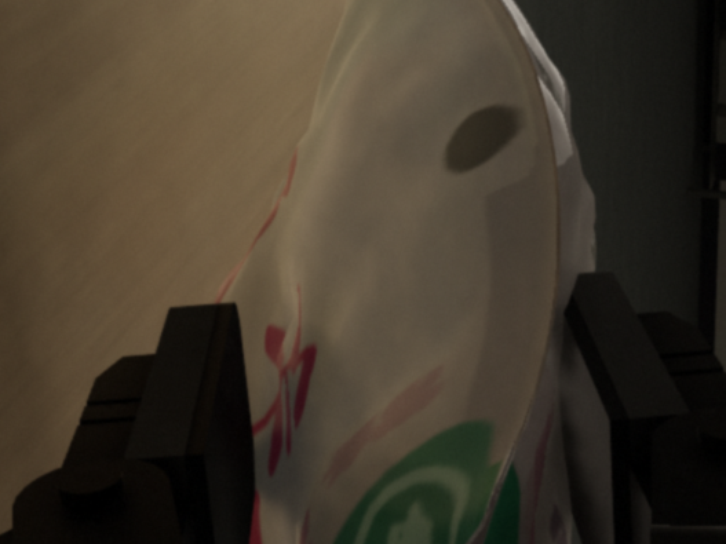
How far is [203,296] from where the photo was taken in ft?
1.21

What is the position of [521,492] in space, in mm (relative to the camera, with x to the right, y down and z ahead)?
(11, 15, 106)

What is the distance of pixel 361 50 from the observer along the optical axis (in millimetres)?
172

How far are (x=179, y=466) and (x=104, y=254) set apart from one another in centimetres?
20.2

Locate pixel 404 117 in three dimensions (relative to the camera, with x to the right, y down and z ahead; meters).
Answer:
(0.004, -0.015, 0.149)

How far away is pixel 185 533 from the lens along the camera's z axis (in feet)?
0.40

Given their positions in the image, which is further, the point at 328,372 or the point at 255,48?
the point at 255,48

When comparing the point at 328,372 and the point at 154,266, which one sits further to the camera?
the point at 154,266

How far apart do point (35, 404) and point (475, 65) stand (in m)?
0.18

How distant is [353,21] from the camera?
7.36 inches

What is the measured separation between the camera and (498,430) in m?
0.11

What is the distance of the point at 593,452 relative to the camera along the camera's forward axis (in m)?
0.13

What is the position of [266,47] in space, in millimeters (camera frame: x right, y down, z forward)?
(-25, -58, 386)

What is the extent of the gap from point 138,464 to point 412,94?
0.166ft

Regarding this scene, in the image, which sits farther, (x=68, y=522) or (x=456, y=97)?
(x=456, y=97)

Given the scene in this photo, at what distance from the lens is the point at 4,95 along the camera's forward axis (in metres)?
0.28

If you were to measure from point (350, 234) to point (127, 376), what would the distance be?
0.03 metres

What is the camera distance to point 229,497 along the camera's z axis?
0.454 ft

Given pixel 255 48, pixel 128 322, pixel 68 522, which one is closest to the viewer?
pixel 68 522

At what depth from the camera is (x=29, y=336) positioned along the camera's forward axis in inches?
11.67

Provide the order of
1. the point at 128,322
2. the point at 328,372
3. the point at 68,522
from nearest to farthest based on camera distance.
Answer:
the point at 68,522 < the point at 328,372 < the point at 128,322

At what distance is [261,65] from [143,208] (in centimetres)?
6.7

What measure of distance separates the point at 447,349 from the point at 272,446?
0.04 meters
